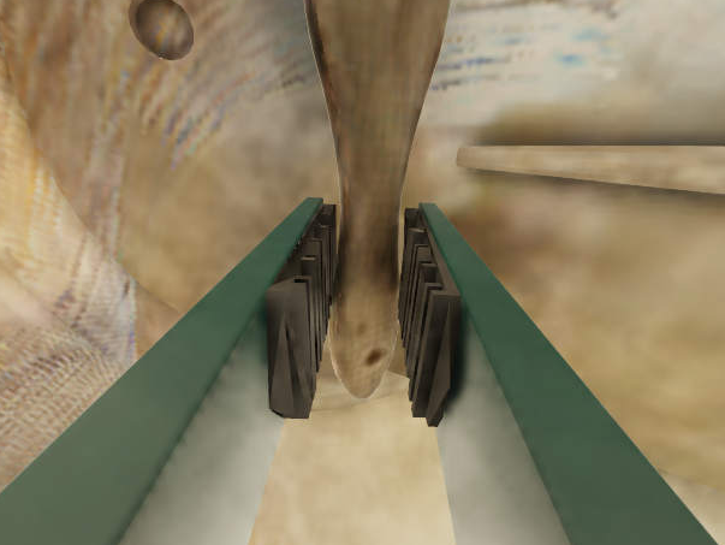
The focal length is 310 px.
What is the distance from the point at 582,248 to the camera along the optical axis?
0.303 feet

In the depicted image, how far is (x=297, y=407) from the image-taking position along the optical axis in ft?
0.15

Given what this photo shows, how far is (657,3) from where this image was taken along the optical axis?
6.5 cm

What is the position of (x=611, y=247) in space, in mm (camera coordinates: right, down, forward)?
(73, -7, 88)

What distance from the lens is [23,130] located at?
0.302ft

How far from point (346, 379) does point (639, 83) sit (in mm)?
103

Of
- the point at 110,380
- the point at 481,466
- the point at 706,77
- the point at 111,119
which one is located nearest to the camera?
the point at 481,466

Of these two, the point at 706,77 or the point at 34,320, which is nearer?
the point at 706,77

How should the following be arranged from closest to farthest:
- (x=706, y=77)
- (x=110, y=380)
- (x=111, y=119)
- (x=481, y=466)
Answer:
(x=481, y=466) → (x=706, y=77) → (x=111, y=119) → (x=110, y=380)

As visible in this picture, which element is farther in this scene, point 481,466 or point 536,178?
point 536,178

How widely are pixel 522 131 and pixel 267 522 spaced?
0.558 feet

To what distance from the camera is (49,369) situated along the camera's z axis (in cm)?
10.4

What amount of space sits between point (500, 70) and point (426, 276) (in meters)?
0.07

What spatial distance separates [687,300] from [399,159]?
9.2 centimetres

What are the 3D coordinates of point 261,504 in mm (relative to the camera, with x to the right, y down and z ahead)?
(-42, 97, 131)

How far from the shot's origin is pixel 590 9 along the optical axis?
7.0 centimetres

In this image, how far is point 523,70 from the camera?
82mm

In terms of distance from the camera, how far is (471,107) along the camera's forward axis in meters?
0.09

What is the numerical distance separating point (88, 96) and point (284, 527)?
164mm

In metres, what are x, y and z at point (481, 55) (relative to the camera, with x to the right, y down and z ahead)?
(0.033, -0.060, 0.085)

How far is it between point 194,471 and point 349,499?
5.95 inches

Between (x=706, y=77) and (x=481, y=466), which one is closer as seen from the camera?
(x=481, y=466)

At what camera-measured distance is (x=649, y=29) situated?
2.64 inches
